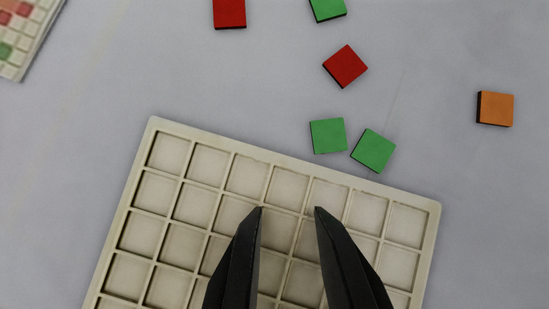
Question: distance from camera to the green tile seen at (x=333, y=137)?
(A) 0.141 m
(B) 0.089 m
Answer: A

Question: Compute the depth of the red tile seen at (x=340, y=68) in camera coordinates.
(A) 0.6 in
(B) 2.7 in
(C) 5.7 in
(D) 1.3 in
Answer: C

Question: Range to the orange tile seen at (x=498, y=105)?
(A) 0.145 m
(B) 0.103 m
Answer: A

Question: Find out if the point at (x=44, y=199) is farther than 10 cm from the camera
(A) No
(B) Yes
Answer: B

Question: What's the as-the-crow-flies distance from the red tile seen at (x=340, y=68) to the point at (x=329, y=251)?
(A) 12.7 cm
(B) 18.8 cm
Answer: A

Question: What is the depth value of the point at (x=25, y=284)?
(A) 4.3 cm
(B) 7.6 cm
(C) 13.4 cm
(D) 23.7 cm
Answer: C

